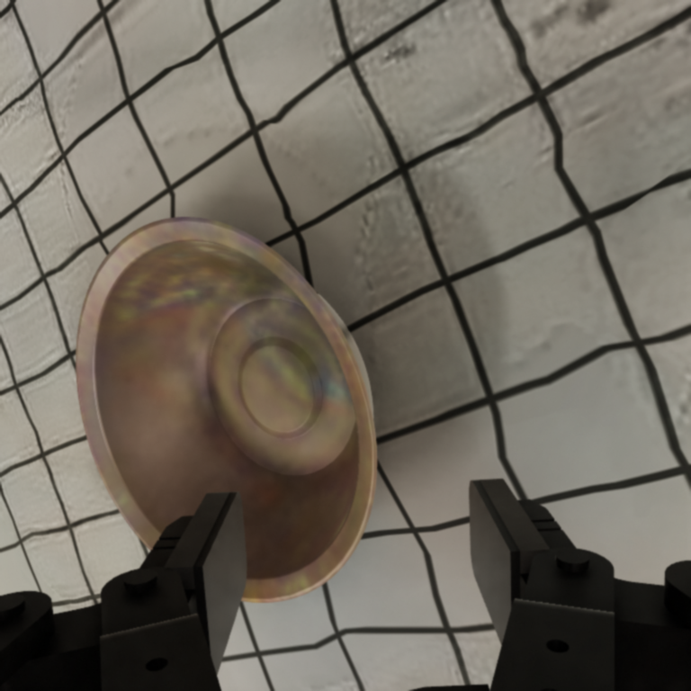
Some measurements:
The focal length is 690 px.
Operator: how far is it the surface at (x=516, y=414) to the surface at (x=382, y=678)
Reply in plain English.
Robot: In the real scene, the surface at (x=516, y=414) and the surface at (x=382, y=678) are separated by 123 millimetres, point to point.
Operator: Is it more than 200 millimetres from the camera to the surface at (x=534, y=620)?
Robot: no
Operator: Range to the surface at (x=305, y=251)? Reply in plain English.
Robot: From where the picture was taken, the surface at (x=305, y=251) is about 252 millimetres away.
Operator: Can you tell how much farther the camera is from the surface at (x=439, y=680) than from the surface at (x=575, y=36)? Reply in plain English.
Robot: Seen from the camera, the surface at (x=439, y=680) lies further off than the surface at (x=575, y=36) by about 63 millimetres.
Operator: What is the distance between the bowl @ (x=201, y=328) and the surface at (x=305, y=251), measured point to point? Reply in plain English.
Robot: distance from the bowl @ (x=201, y=328) to the surface at (x=305, y=251) is roughly 58 millimetres
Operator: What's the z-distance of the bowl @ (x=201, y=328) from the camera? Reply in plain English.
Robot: The camera sees the bowl @ (x=201, y=328) at a depth of 278 millimetres.
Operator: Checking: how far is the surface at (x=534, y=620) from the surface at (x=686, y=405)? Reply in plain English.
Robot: The 3D distance between the surface at (x=534, y=620) and the surface at (x=686, y=405) comes to 134 millimetres.
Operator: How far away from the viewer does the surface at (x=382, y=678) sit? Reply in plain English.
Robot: Measured from the camera, the surface at (x=382, y=678) is 267 millimetres away.
